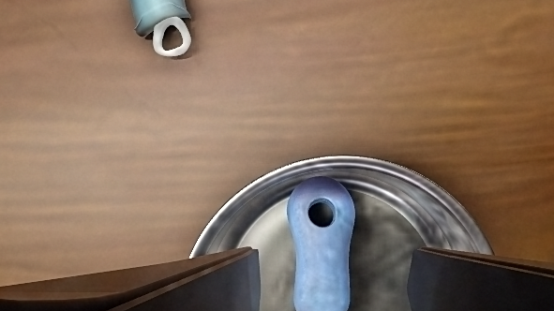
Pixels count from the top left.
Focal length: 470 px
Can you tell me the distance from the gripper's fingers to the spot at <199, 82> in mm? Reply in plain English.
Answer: The distance separating the spot at <199, 82> from the fingertips is 99 millimeters.
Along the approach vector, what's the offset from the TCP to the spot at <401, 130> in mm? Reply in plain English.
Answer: The spot at <401, 130> lies ahead of the gripper tips, along the gripper axis, by 79 millimeters.
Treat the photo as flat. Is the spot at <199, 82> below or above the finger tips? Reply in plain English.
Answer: The spot at <199, 82> appears above the finger tips in the photo.
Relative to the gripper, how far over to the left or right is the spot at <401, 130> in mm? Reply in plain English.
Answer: The sideways correction needed to align the end effector with the spot at <401, 130> is 29 millimeters to the right.
